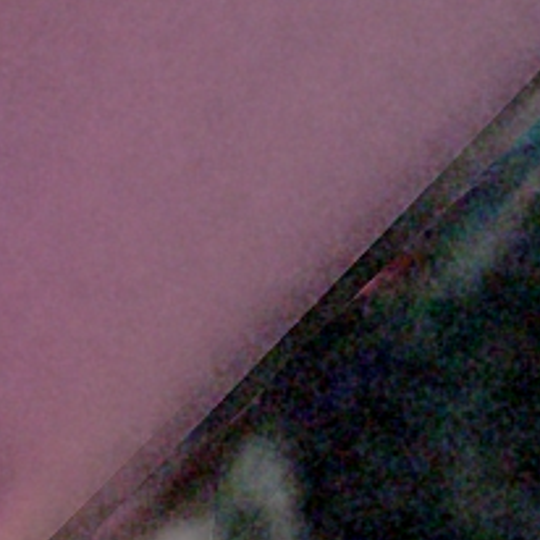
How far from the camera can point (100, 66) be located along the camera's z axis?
11.7 cm

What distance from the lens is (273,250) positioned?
0.183m

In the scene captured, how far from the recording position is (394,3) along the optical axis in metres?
0.171

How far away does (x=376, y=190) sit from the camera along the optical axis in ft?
0.685

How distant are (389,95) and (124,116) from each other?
0.247 feet

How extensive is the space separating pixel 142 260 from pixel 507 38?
0.115m

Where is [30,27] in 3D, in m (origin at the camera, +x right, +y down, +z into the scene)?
(-0.023, -0.024, 0.104)

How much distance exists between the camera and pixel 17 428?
0.469 ft

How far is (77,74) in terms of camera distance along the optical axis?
0.114 metres

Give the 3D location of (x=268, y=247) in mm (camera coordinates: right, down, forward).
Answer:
(0, -4, 180)

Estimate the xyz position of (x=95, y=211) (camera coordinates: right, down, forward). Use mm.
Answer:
(-21, -7, 131)

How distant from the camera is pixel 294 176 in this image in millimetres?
174

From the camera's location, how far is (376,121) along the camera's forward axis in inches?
7.50

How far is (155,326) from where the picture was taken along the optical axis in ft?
0.528
